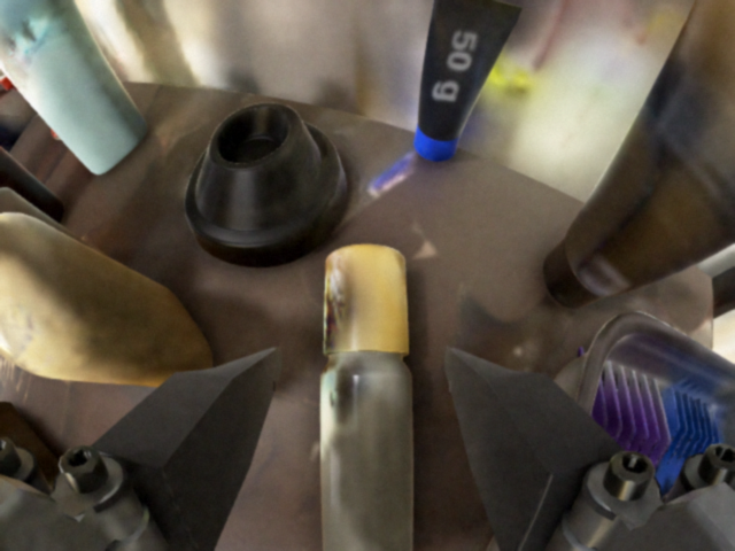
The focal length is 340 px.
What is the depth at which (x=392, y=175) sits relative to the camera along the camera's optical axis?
163 millimetres

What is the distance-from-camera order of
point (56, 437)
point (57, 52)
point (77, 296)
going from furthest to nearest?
point (56, 437), point (57, 52), point (77, 296)

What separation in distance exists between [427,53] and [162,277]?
0.15 m

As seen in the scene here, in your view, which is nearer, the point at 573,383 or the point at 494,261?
the point at 573,383

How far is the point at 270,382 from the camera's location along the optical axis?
77 mm

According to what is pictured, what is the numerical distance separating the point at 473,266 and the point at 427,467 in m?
0.09

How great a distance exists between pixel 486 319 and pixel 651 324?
70 millimetres

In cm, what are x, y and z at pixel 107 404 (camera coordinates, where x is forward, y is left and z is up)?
(12.4, 12.7, -6.3)

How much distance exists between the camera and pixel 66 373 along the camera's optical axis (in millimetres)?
57

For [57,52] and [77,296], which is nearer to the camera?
[77,296]

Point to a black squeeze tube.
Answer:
(474, 45)

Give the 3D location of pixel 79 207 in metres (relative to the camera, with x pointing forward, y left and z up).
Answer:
(0.162, 0.185, 0.044)

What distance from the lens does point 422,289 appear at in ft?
0.47

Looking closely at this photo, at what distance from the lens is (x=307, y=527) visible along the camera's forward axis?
111mm

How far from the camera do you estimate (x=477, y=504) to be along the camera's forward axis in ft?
0.37

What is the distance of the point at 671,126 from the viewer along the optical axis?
0.06 metres

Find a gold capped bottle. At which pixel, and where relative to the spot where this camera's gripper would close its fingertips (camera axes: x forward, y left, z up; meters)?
[378, 521], offset (-0.004, -0.005, -0.055)

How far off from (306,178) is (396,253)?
49 mm

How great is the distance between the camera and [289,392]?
0.426 ft
